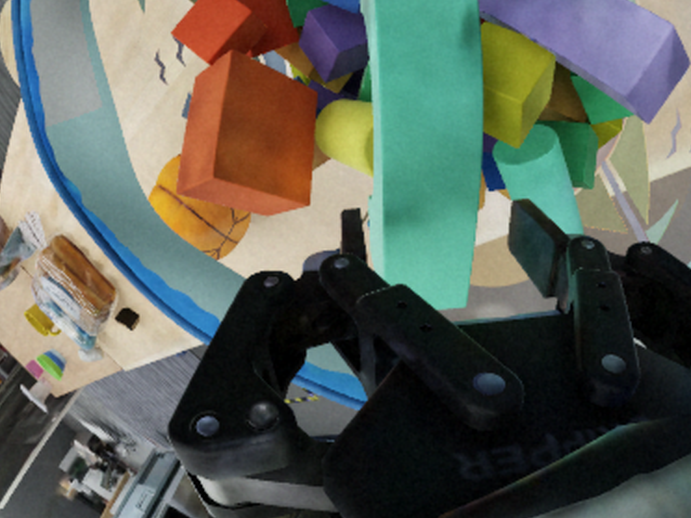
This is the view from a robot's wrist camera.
Question: Sideways and up-down adjustment to point the claw at the red square block @ (249, 151)?
Answer: left by 80 mm, up by 11 mm

Question: Are you pointing at the large green arch @ (402, 19) closely enough that the miss is under 30 mm? Answer yes or no.
Answer: no

Question: relative position of the surface at (463, 8) wrt fingertips in gripper coords
Answer: right by 10 mm, up by 79 mm, forward by 12 mm

